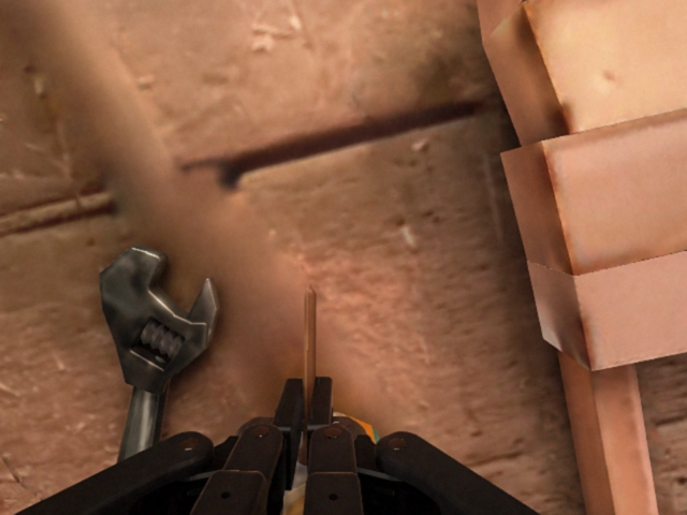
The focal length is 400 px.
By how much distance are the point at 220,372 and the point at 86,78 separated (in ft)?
0.511

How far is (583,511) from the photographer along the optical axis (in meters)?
0.219

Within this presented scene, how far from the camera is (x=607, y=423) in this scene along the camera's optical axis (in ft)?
0.594

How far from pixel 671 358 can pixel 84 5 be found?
1.089 ft

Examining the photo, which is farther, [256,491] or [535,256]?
[535,256]

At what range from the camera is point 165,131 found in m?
0.191

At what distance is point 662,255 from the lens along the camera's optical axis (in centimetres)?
13.6

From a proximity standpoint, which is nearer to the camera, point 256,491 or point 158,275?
point 256,491

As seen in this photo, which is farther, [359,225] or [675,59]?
[359,225]

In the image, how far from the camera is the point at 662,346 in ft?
0.462

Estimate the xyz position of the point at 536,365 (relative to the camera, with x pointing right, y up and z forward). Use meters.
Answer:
(0.099, -0.056, 0.208)

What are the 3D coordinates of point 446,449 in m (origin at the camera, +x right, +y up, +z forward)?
(0.055, -0.102, 0.215)

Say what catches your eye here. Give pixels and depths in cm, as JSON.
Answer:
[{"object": "grey adjustable wrench", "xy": [145, 333], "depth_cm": 19.3}, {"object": "light wood plank", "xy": [626, 193], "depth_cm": 13.3}]

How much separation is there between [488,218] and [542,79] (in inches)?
2.99

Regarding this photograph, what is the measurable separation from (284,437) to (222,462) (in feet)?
0.065

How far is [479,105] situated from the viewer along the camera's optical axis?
18.9 cm

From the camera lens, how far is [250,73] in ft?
0.614

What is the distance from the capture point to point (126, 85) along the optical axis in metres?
0.188
